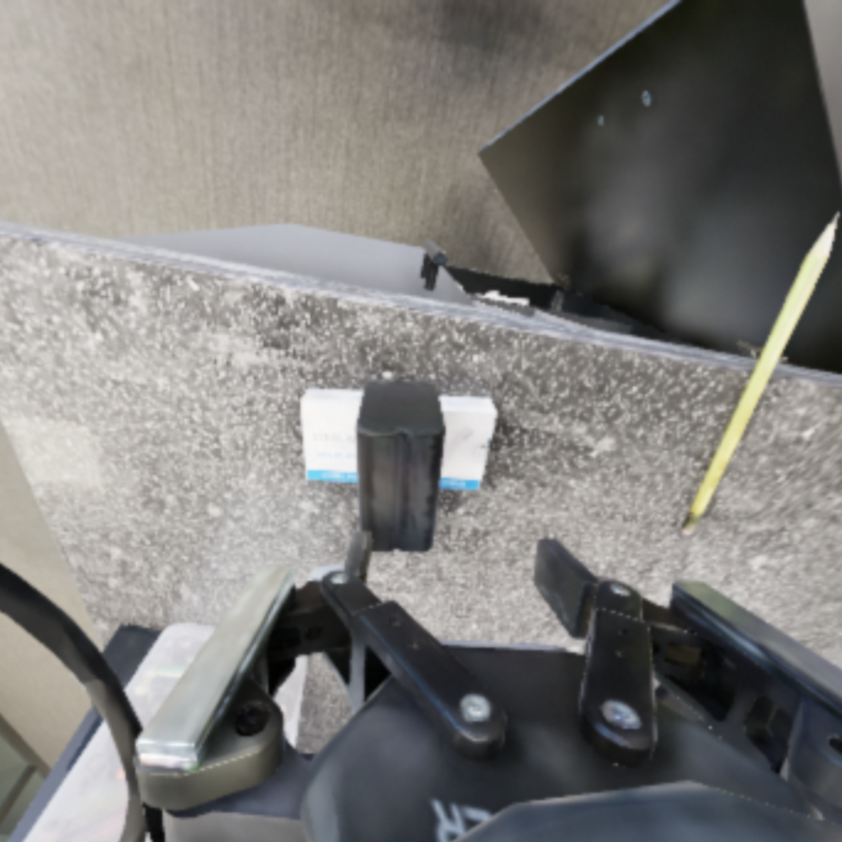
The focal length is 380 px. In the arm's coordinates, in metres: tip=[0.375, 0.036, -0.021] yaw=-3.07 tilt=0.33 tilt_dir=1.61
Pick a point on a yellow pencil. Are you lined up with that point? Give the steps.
Yellow pencil: at (803, 291)
Where the gripper would land: (435, 458)
Gap right in the picture ~ 0.169 m
Gap up in the picture ~ 0.096 m
Picture right, in the arm's axes = (cos(yaw), sin(yaw)) = (cos(-3.07), sin(-3.07)) = (-0.997, -0.072)
Picture up, in the arm's axes = (-sin(yaw), cos(yaw)) = (0.072, -0.997)
Move = gap right * picture right + gap up * picture up = 0.169 * (-0.997, -0.072) + 0.096 * (0.072, -0.997) = (-0.162, -0.108) m
Target = tip + move = (0.375, 0.036) + (-0.162, -0.108) = (0.213, -0.072) m
Length of the move = sqrt((-0.162)**2 + (-0.108)**2) = 0.195 m
Lined up (within 0.02 m)? 0.195 >= 0.02, so no
